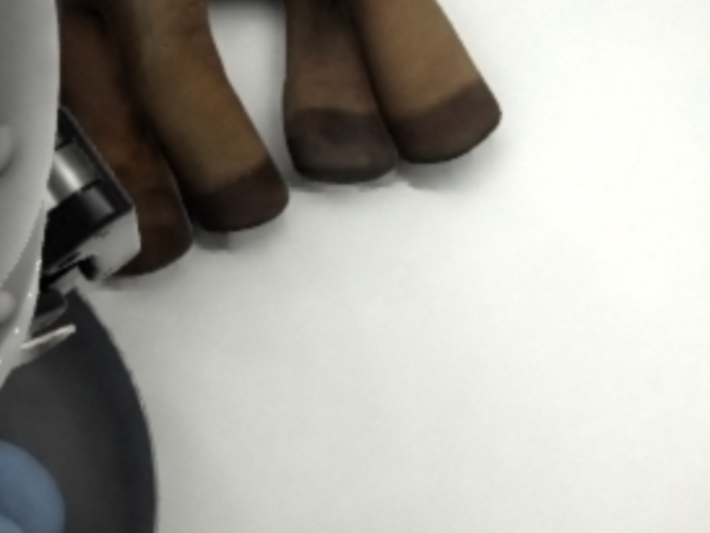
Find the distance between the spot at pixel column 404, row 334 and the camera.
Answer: 28.3 inches
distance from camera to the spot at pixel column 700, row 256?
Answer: 29.0 inches
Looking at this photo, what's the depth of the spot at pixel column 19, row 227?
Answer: 12.4 inches
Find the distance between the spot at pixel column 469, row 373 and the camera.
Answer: 28.3 inches
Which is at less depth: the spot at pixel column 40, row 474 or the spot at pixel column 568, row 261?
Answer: the spot at pixel column 40, row 474
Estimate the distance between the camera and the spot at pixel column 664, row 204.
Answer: 29.1 inches
